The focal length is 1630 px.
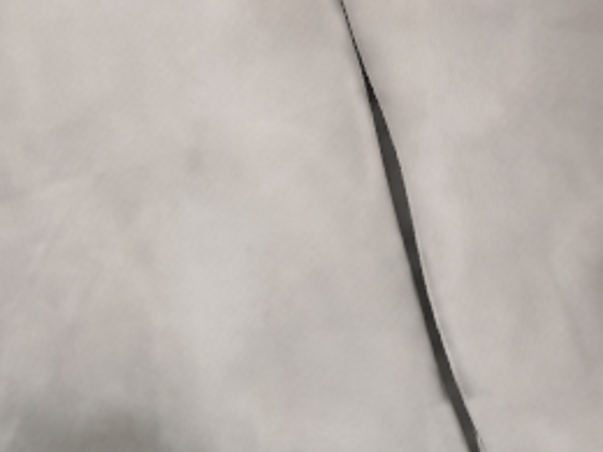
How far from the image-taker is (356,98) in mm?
405

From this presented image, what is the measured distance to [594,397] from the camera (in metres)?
0.42

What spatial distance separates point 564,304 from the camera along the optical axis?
416 millimetres

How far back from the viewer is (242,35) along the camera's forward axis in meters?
0.40

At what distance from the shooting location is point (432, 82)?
1.330 feet

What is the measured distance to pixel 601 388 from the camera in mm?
424

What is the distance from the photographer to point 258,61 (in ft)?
1.32

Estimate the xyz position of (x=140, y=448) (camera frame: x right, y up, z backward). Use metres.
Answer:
(-0.043, -0.060, -0.438)

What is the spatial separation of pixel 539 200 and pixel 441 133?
30 millimetres

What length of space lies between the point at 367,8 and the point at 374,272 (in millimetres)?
67

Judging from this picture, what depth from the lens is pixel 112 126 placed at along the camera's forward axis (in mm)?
410

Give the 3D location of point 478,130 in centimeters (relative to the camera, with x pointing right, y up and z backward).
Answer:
(4.4, 2.4, -40.7)

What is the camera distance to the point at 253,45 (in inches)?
15.85

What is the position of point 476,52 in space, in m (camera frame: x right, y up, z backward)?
(0.043, 0.043, -0.402)
